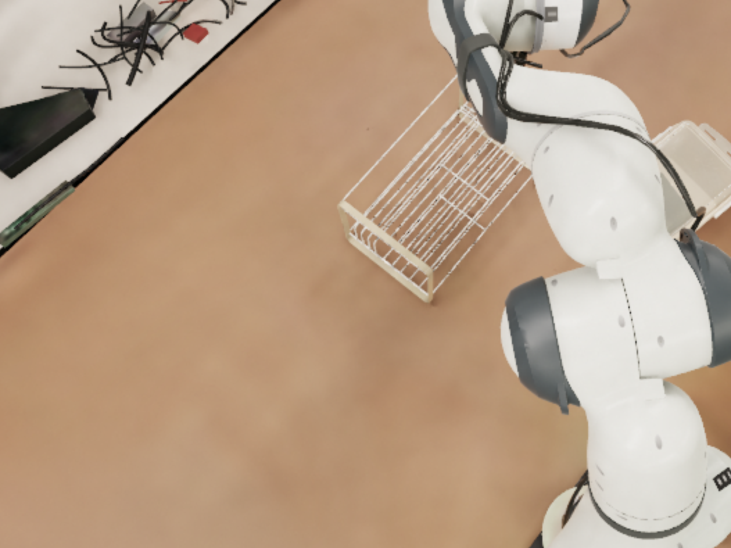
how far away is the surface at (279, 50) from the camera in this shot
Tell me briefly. In camera coordinates, the surface at (279, 50) has a depth of 1.58 m.
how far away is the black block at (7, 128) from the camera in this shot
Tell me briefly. In camera coordinates, the black block at (7, 128) has a depth of 1.52 m.
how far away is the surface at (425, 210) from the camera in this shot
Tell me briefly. In camera coordinates, the surface at (425, 210) has a depth of 1.44 m.
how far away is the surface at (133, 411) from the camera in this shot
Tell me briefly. In camera coordinates, the surface at (133, 411) has a depth of 1.40 m.
